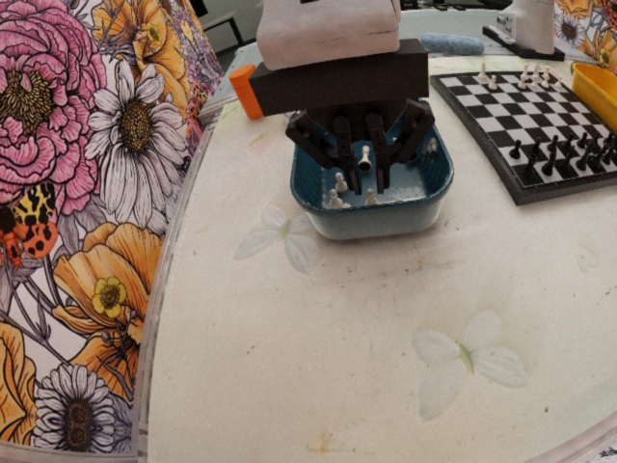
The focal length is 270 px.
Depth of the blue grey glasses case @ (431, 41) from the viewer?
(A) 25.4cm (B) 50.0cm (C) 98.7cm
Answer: (B) 50.0cm
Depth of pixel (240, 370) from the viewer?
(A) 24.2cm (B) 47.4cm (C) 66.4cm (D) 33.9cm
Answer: (A) 24.2cm
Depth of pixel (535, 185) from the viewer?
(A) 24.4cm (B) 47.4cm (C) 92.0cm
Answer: (A) 24.4cm
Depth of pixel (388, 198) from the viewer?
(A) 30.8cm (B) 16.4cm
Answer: (A) 30.8cm
